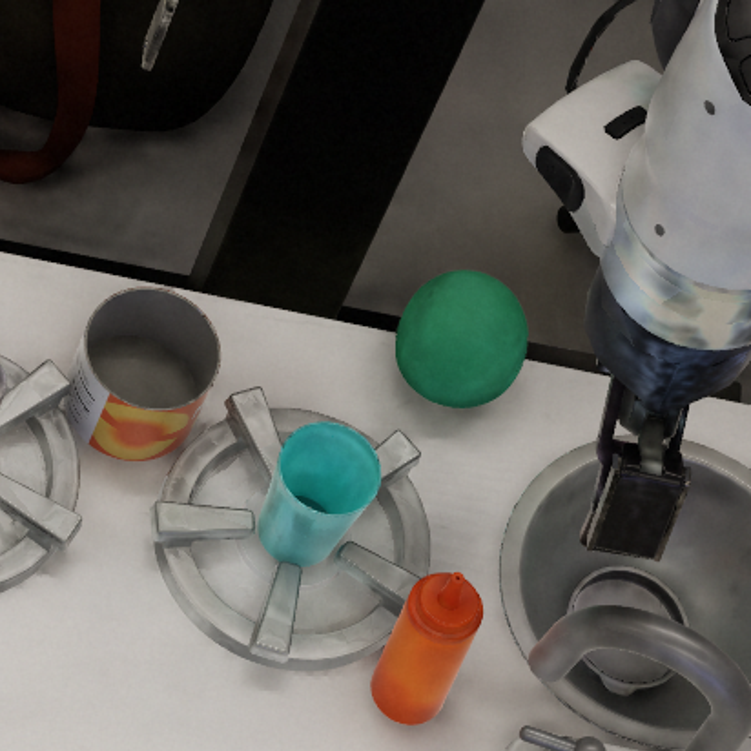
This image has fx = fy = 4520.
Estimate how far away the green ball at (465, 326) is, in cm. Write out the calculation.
Actual size ≈ 6.8 cm
Endpoints: (439, 406), (484, 271)
Apparent size = √((484 - 439)² + (406 - 271)²) = 142 px
Depth = focal length · actual size / apparent size = 4520 · 6.8 / 142 = 216.5 cm
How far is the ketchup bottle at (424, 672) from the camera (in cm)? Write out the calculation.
Actual size ≈ 3.5 cm
Endpoints: (383, 653), (451, 685)
Apparent size = √((451 - 383)² + (685 - 653)²) = 75 px
Depth = focal length · actual size / apparent size = 4520 · 3.5 / 75 = 210.9 cm
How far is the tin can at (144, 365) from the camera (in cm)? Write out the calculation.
Actual size ≈ 8.4 cm
Endpoints: (103, 453), (178, 293)
Apparent size = √((178 - 103)² + (453 - 293)²) = 177 px
Depth = focal length · actual size / apparent size = 4520 · 8.4 / 177 = 214.5 cm
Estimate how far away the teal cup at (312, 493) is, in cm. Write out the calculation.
Actual size ≈ 4.5 cm
Endpoints: (271, 480), (364, 510)
Apparent size = √((364 - 271)² + (510 - 480)²) = 98 px
Depth = focal length · actual size / apparent size = 4520 · 4.5 / 98 = 207.6 cm
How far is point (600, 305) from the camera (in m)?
1.902
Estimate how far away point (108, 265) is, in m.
2.667
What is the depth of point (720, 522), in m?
2.223
